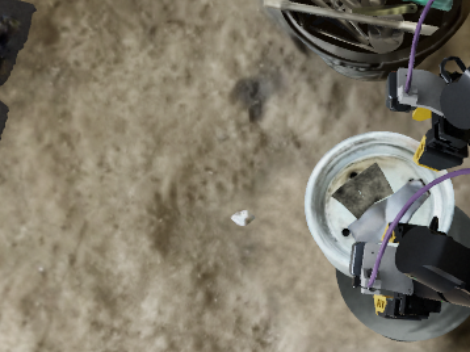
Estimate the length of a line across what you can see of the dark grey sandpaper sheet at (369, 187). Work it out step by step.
Real size ~ 7.3 cm
Opposite edges: (344, 206), (385, 176)
Size in pixels = sqrt((385 - 344)**2 + (206 - 176)**2) = 51 px
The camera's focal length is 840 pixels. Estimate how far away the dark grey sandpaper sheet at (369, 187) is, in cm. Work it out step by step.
Distance from the camera = focal length * real size / size in pixels = 840 * 7.3 / 51 = 120.2 cm
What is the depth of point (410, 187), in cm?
116.9
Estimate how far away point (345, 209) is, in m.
1.17
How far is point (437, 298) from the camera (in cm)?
99.4
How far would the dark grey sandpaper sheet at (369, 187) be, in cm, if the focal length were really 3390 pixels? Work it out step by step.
Distance from the camera = focal length * real size / size in pixels = 3390 * 7.3 / 51 = 485.2 cm
